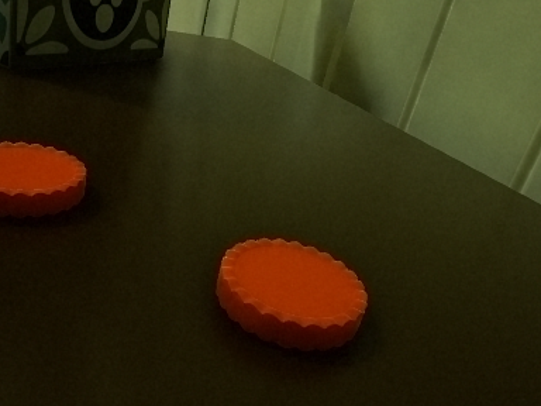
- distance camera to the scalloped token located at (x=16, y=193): 11.6 cm
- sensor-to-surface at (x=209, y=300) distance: 10.9 cm
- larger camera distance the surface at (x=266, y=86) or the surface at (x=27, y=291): the surface at (x=266, y=86)
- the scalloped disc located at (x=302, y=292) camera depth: 10.8 cm
